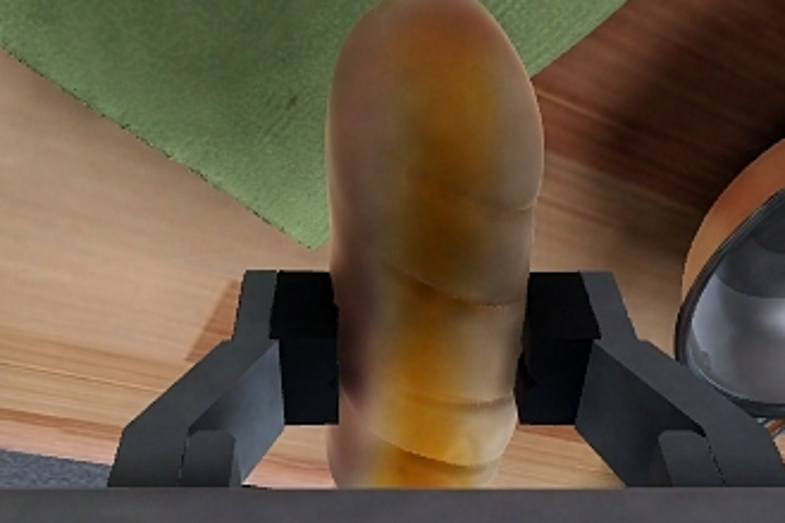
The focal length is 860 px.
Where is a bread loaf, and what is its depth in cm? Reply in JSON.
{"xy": [406, 388], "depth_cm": 12.3}
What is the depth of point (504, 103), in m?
0.098
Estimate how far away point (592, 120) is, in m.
0.185
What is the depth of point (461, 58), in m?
0.096
